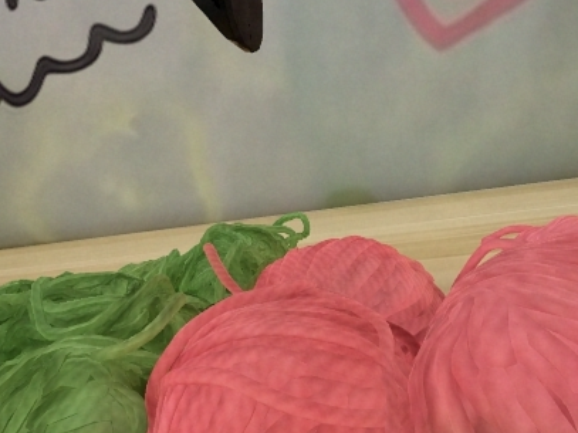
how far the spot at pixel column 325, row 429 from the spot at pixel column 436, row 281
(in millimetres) 158 mm.
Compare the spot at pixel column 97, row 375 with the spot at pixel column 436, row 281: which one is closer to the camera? The spot at pixel column 97, row 375.
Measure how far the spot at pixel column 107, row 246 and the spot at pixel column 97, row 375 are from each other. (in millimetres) 364 mm.
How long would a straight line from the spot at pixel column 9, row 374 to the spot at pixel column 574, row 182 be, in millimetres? 400 mm.
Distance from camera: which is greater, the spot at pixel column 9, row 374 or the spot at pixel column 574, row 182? The spot at pixel column 574, row 182.
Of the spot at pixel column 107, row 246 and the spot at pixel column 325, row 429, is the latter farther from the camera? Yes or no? No.
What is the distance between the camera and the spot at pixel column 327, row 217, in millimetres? 422 mm.
